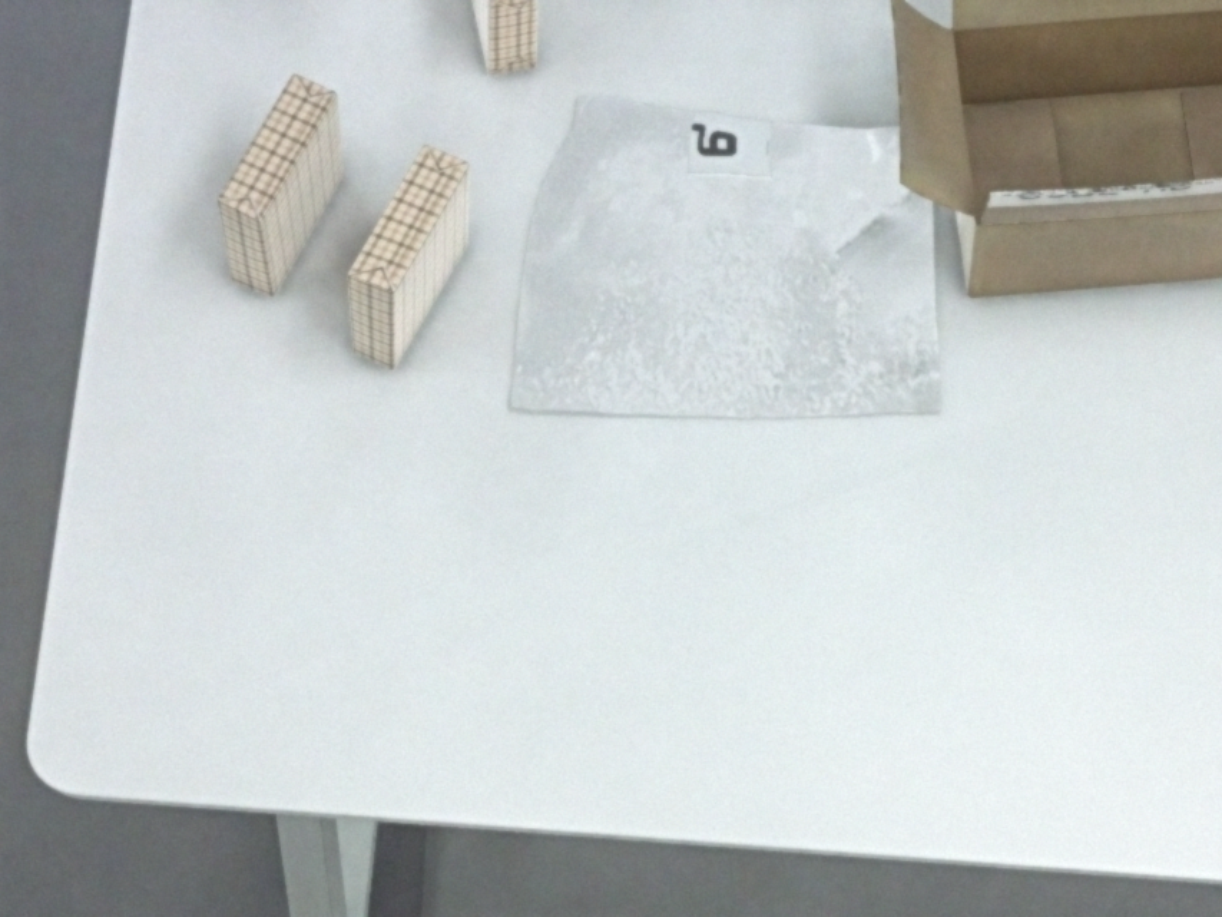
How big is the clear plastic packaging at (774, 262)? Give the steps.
Actual size ≈ 25.4 cm
Endpoints: (525, 252), (933, 269)
Size in pixels = √((933 − 525)² + (269 − 252)²) = 408 px
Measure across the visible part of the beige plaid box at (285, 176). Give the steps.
Actual size ≈ 13.5 cm
Endpoints: (230, 275), (334, 91)
Size in pixels = √((334 − 230)² + (275 − 91)²) = 211 px
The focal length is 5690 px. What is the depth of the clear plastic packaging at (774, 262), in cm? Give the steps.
Distance = focal length × actual size ÷ size in pixels = 5690 × 25.4 ÷ 408 = 354.2 cm
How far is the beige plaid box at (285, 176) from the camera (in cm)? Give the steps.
Distance = focal length × actual size ÷ size in pixels = 5690 × 13.5 ÷ 211 = 364.1 cm
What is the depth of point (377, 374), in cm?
351.1
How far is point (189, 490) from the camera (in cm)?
347.3
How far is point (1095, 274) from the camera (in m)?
3.524
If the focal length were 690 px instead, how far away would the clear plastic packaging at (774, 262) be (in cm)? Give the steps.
Distance = focal length × actual size ÷ size in pixels = 690 × 25.4 ÷ 408 = 43.0 cm
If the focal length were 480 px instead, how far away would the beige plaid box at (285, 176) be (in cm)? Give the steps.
Distance = focal length × actual size ÷ size in pixels = 480 × 13.5 ÷ 211 = 30.7 cm
